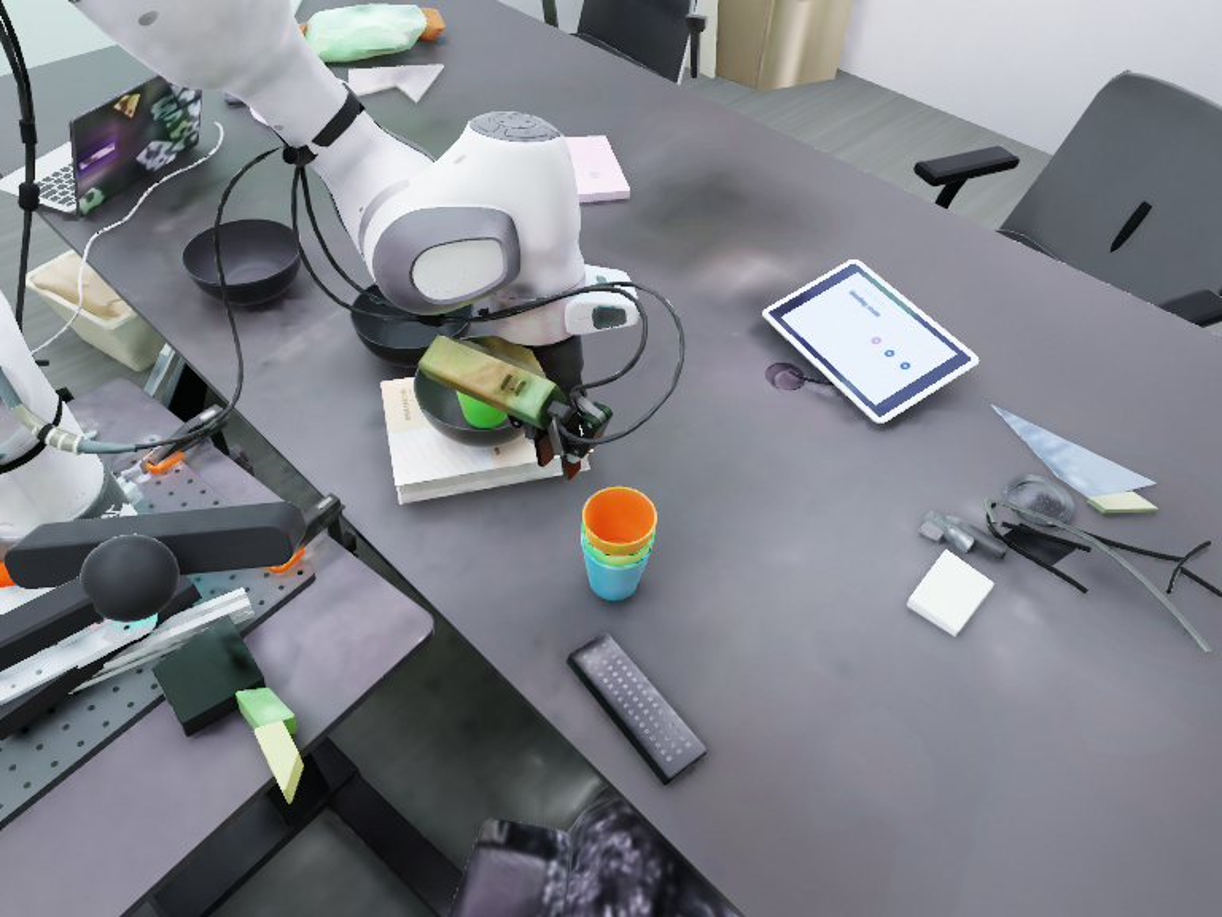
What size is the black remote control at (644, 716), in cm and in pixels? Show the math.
Real size ≈ 16.8 cm
Edge pixels: (586, 643), (687, 769)
Size in the image = √((687 − 586)² + (769 − 643)²) = 161 px
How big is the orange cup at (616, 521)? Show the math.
Real size ≈ 8.0 cm
Edge pixels: (582, 521), (657, 521)
Size in the image = 657 − 582 = 75 px
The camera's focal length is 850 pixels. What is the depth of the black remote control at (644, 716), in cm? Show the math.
Depth = focal length × real size / size in the image = 850 × 16.8 / 161 = 88.7 cm
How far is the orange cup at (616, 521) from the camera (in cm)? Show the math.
Depth = focal length × real size / size in the image = 850 × 8.0 / 75 = 90.7 cm
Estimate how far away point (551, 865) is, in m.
0.823
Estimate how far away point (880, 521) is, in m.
1.070
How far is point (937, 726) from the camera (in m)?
0.889
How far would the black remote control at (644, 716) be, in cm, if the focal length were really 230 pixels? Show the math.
Depth = focal length × real size / size in the image = 230 × 16.8 / 161 = 24.0 cm
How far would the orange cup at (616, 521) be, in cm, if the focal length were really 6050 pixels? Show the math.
Depth = focal length × real size / size in the image = 6050 × 8.0 / 75 = 645.3 cm
